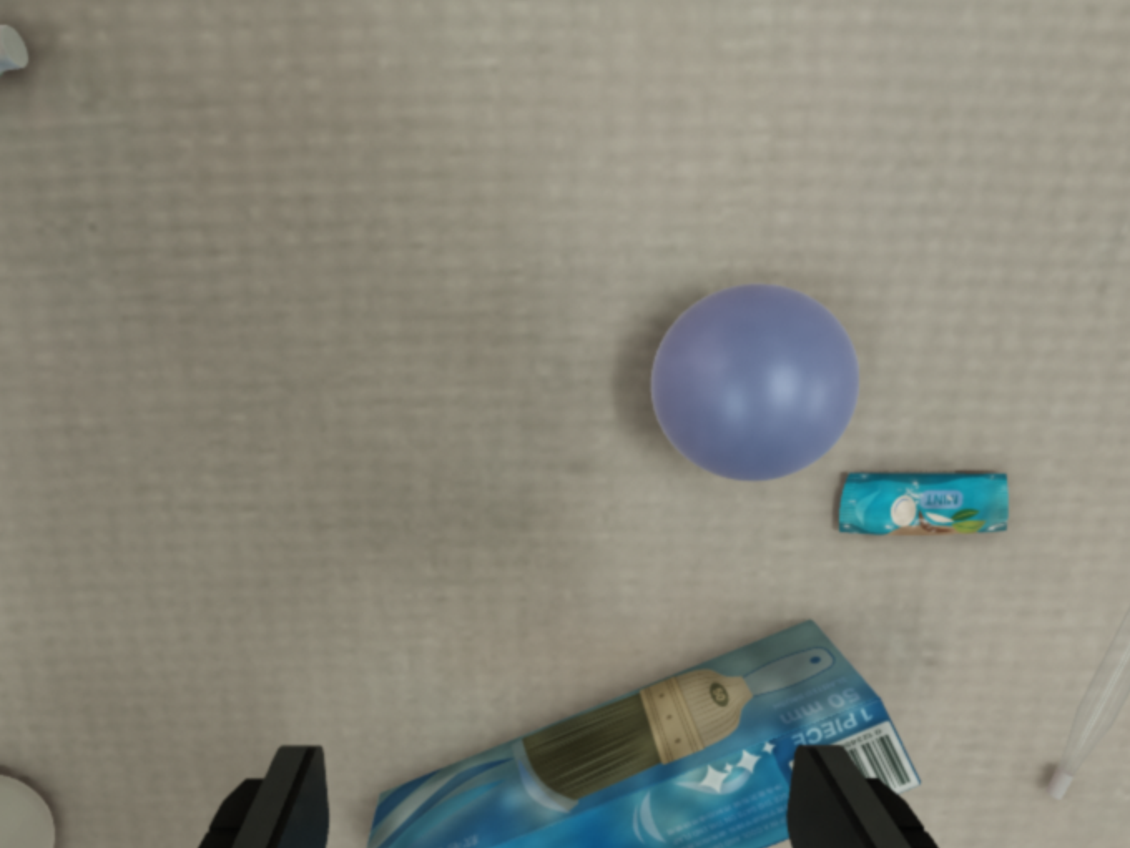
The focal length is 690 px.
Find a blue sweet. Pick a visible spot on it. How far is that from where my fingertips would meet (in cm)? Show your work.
Where the fingertips would meet: pixel (556, 762), depth ≈ 13.1 cm
Blue sweet: pixel (883, 496), depth ≈ 26.0 cm
Ahead = object depth - fingertip depth = 26.0 - 13.1 = 12.9 cm
Right of the fingertips ≈ 13.2 cm
Down from the fingertips ≈ -4.1 cm
Straight-line distance = sqrt(ahead^2 + right^2 + down^2) = sqrt(12.9^2 + 13.2^2 + (-4.1)^2) = 18.9 cm
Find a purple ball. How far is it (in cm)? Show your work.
Location: (748, 363)
Edge pixels: (651, 381), (859, 381)
Apparent size = 859 - 651 = 208 px
Real size ≈ 6.0 cm
Depth = focal length * real size / apparent size = 690 * 6.0 / 208 = 19.9 cm
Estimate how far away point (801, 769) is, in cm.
12.1
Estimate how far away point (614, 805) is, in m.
0.239
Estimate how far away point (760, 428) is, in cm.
19.8
